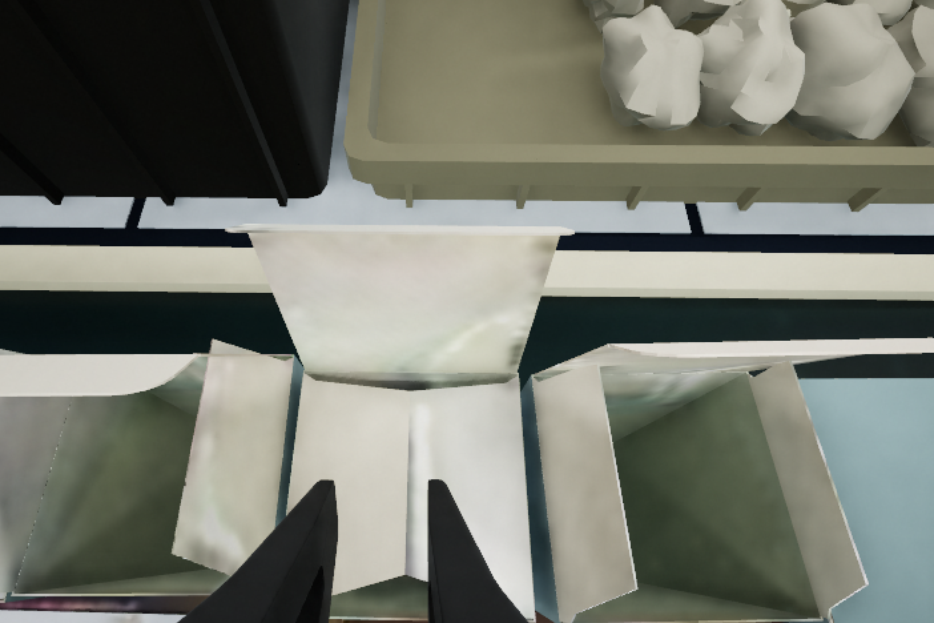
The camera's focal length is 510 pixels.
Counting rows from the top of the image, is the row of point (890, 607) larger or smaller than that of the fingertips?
Larger.
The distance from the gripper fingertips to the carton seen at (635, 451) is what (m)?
0.186
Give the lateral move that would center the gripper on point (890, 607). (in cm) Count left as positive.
-12.9
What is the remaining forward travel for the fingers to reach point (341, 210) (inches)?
11.9
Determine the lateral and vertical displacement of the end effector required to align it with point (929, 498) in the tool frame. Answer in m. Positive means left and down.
-0.151, 0.032
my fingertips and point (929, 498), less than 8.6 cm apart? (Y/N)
N.
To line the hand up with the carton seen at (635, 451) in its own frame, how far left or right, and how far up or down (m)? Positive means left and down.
-0.111, 0.091
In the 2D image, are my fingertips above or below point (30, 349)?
Below.
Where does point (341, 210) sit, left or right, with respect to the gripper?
left
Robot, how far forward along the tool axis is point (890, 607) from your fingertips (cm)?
1.2
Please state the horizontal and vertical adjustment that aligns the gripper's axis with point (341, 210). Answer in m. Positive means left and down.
0.054, 0.020
